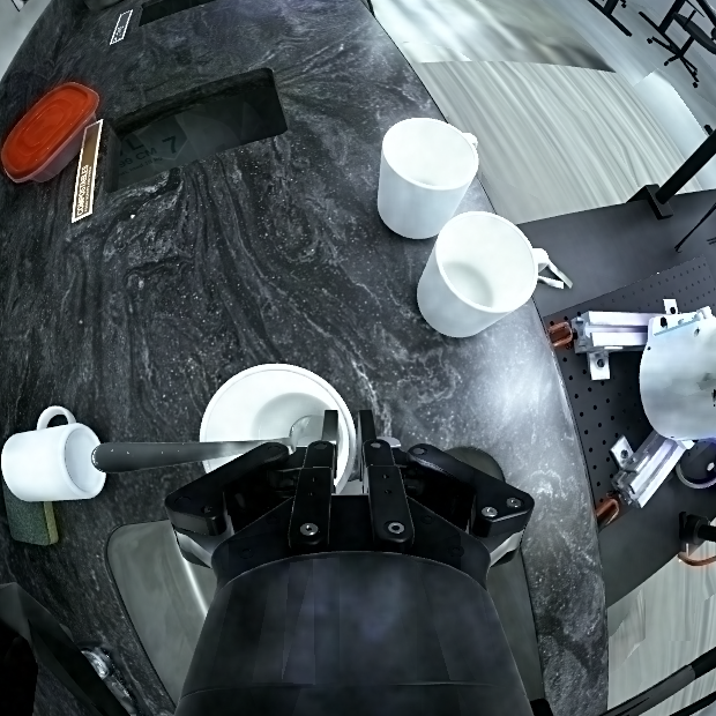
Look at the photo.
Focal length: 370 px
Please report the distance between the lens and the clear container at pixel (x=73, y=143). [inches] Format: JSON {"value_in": 12.8}
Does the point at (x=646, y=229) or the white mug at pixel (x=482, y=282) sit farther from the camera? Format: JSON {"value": "point at (x=646, y=229)"}
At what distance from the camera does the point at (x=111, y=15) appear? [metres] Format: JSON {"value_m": 0.423}
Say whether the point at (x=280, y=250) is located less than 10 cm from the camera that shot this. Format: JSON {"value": false}
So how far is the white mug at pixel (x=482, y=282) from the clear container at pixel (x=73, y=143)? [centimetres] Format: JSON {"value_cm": 52.5}
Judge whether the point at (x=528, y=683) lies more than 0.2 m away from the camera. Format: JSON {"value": true}
